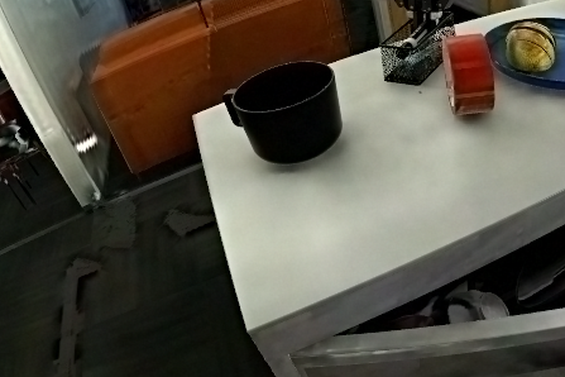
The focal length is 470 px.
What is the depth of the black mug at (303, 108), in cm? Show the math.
Physical size ≈ 11.6 cm
Endpoints: (245, 132), (337, 95)
Apparent size = √((337 - 245)² + (132 - 95)²) = 99 px
Depth = focal length × physical size / apparent size = 470 × 11.6 / 99 = 55.1 cm
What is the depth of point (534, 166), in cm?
48.0
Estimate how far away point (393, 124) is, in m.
0.594
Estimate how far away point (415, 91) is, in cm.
64.7
